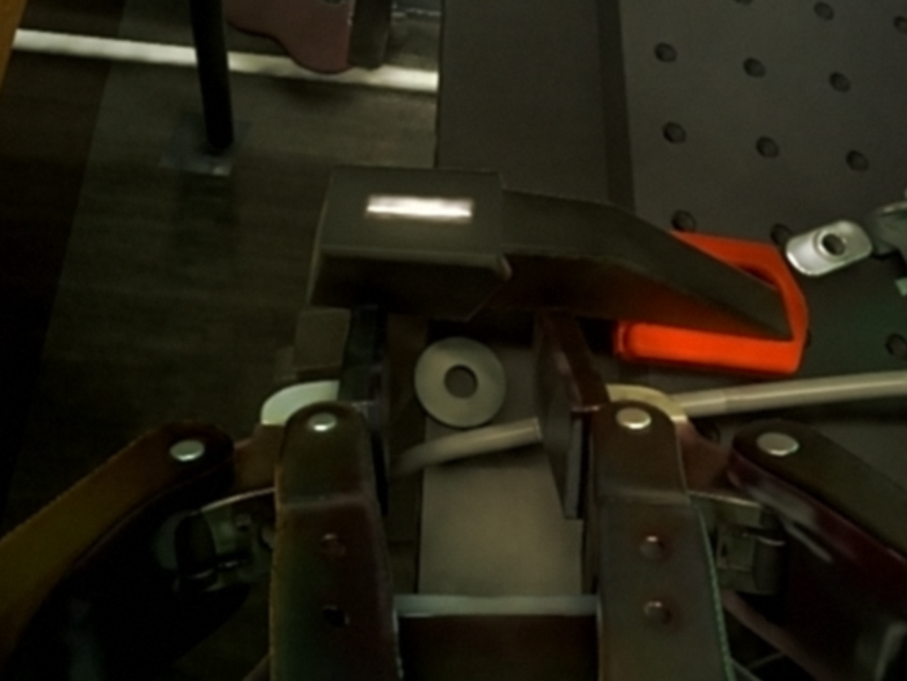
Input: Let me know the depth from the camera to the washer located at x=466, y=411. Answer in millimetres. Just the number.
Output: 165
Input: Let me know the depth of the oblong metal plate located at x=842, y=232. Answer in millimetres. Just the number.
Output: 189
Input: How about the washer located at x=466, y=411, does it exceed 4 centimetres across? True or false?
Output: false
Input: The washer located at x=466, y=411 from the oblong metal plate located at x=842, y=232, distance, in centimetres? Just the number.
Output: 10.3
